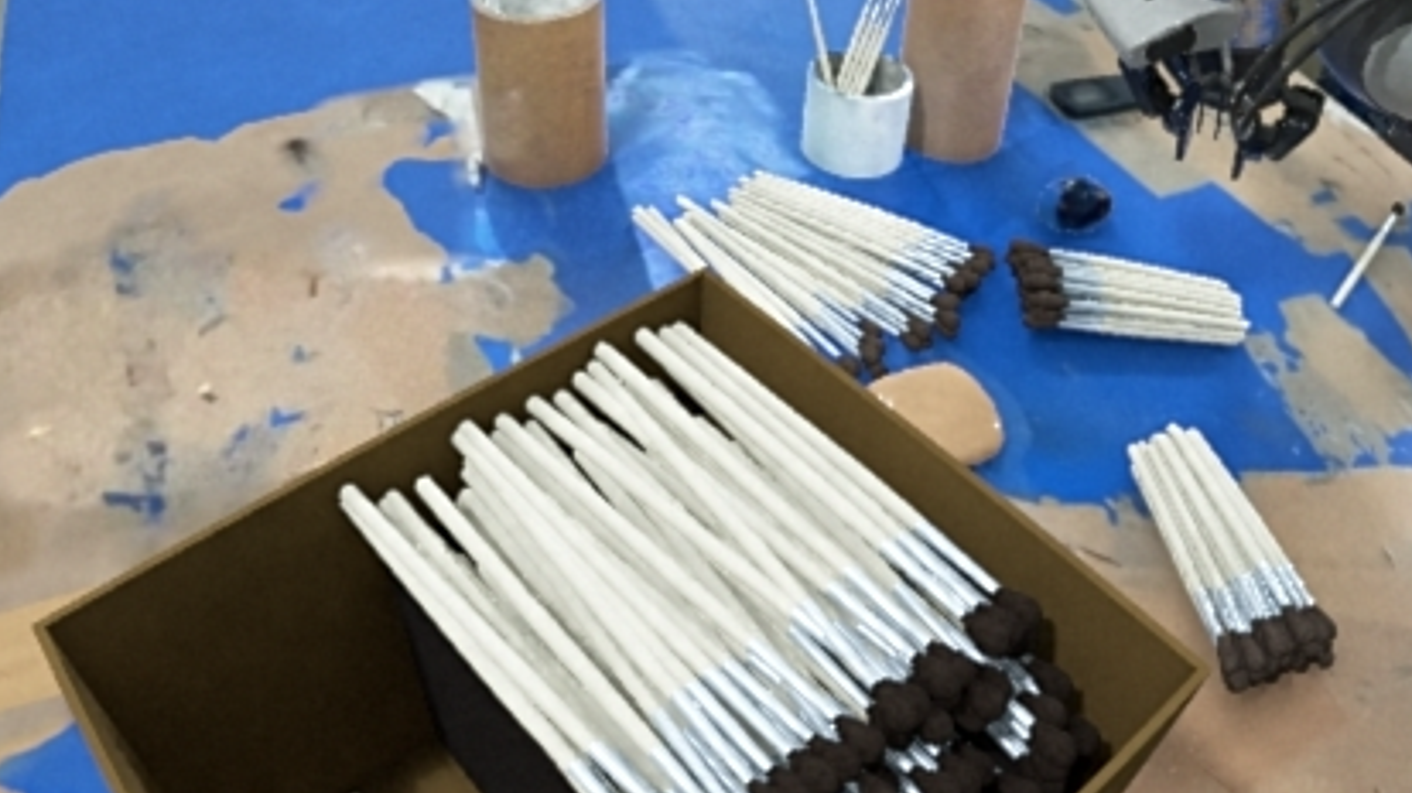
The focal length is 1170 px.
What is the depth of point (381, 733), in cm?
53.7
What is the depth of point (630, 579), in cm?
40.1
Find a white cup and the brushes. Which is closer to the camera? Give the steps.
White cup: at (859, 145), depth ~ 87.3 cm
Brushes: at (685, 746), depth ~ 35.7 cm
Comparison: 35.7 < 87.3
Closer to the camera: brushes
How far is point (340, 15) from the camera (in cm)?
111.4
